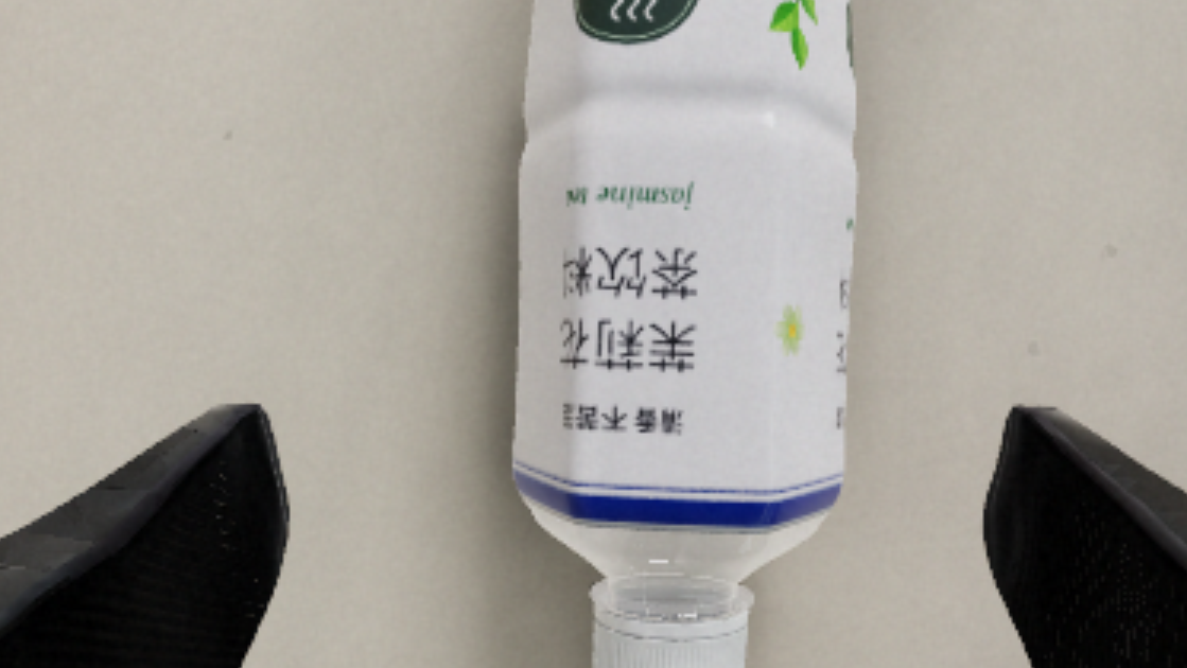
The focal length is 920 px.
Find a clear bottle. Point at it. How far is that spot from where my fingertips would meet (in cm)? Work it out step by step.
Where the fingertips would meet: pixel (636, 463), depth ≈ 12.0 cm
Clear bottle: pixel (650, 446), depth ≈ 15.1 cm
Forward = object depth − fingertip depth = 15.1 − 12.0 = 3.1 cm
Right of the fingertips ≈ 0.2 cm
Down from the fingertips ≈ 0.2 cm
Total distance = √(forward² + right² + down²) = √(3.1² + 0.2² + 0.2²) = 3.1 cm
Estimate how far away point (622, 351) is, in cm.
15.2
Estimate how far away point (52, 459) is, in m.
0.215
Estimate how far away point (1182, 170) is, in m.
0.209
